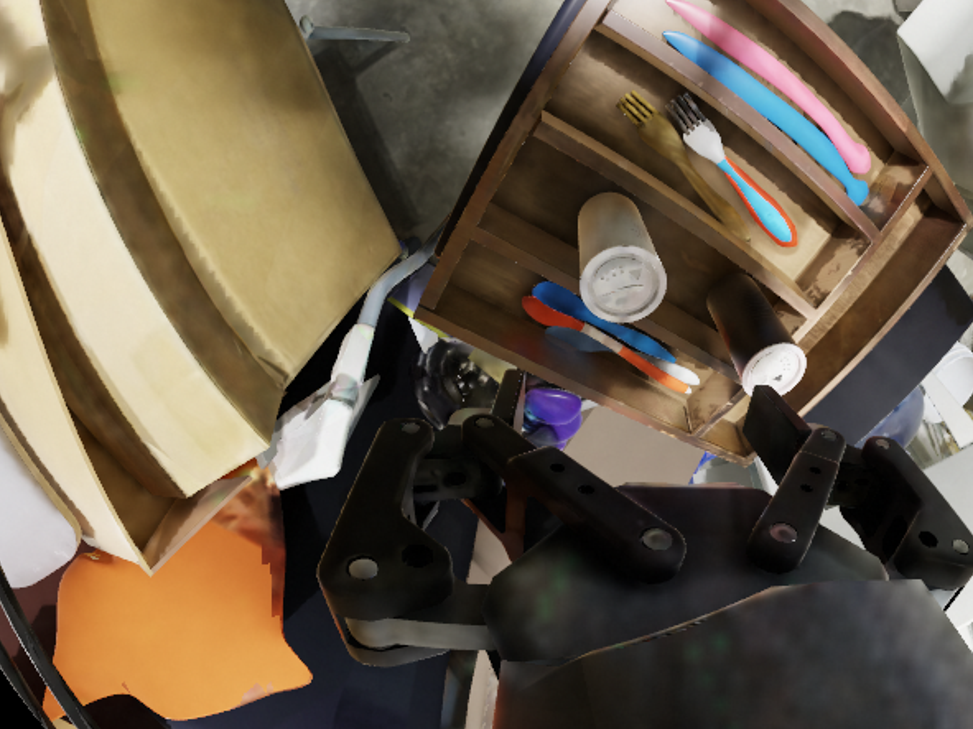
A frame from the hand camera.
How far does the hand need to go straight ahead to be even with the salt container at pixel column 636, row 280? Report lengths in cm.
5.1 cm.
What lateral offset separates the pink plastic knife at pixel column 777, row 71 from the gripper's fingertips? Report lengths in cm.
Right: 10.1 cm.
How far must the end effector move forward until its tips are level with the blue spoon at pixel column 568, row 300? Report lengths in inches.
5.8 in.
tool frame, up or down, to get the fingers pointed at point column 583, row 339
Down.
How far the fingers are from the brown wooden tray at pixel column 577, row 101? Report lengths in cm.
17.2 cm.
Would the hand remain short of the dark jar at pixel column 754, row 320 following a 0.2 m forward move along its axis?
Nope.
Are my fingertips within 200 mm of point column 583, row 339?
Yep.
